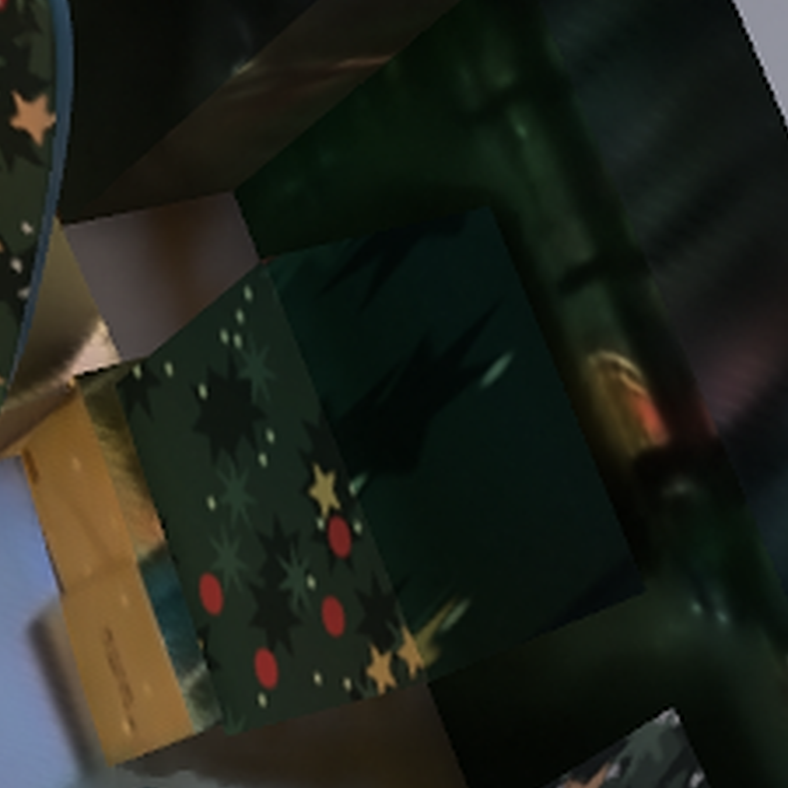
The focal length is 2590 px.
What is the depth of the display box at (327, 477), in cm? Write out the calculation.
True size ≈ 14.5 cm
Endpoints: (56, 586), (563, 384)
Size in pixels = √((563 − 56)² + (586 − 384)²) = 546 px
Depth = focal length × true size ÷ size in pixels = 2590 × 14.5 ÷ 546 = 68.8 cm
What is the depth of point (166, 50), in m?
0.687
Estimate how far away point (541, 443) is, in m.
0.661
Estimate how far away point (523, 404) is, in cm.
66.2
